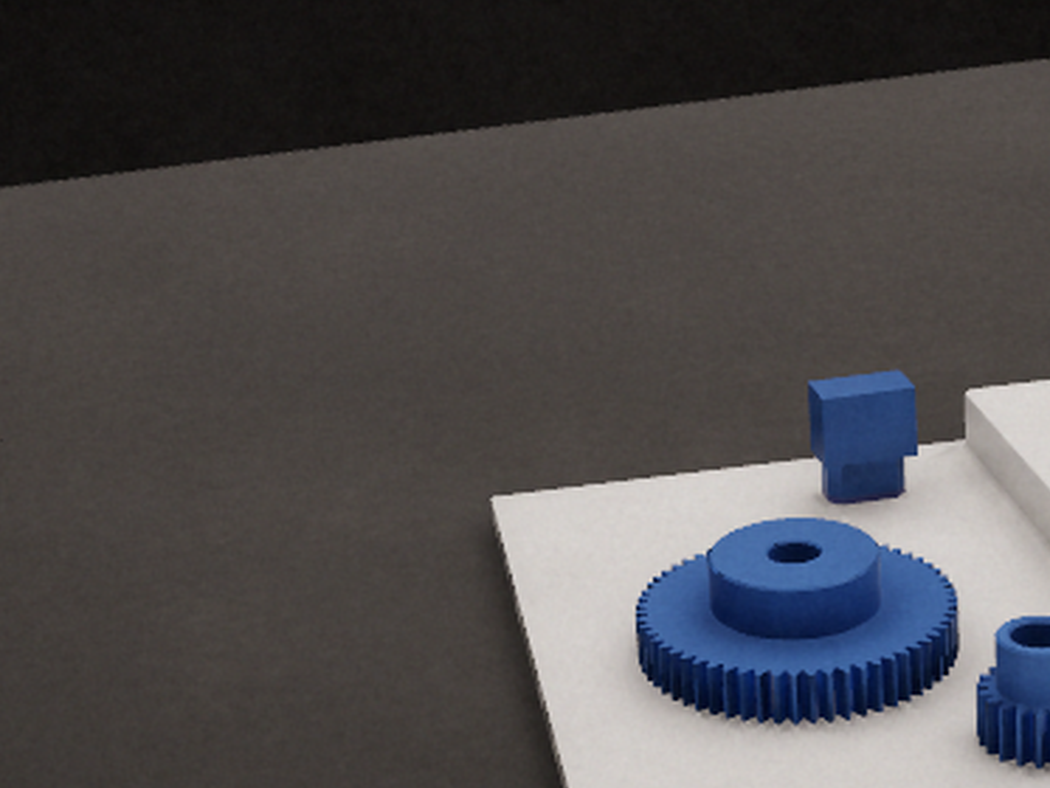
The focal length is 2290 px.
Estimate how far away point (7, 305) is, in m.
0.720
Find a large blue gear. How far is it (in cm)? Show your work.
Position in the image: (823, 634)
Opposite edges: (636, 621), (959, 621)
Size in the image = 959 - 636 = 323 px
True size ~ 6.1 cm
Depth = focal length * true size / size in the image = 2290 * 6.1 / 323 = 43.2 cm
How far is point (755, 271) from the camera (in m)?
0.699
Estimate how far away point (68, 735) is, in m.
0.446
